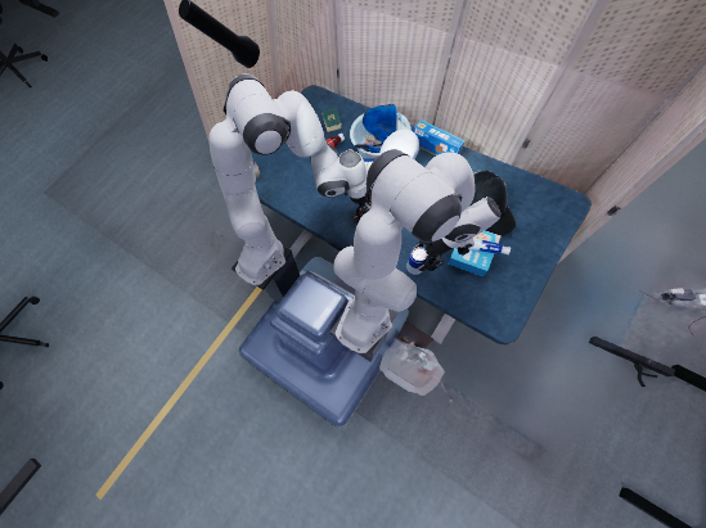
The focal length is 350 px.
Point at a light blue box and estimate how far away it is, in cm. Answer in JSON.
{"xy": [481, 261], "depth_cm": 129.1}
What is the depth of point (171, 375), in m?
2.142
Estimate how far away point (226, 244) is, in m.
2.427
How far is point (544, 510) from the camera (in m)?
1.672
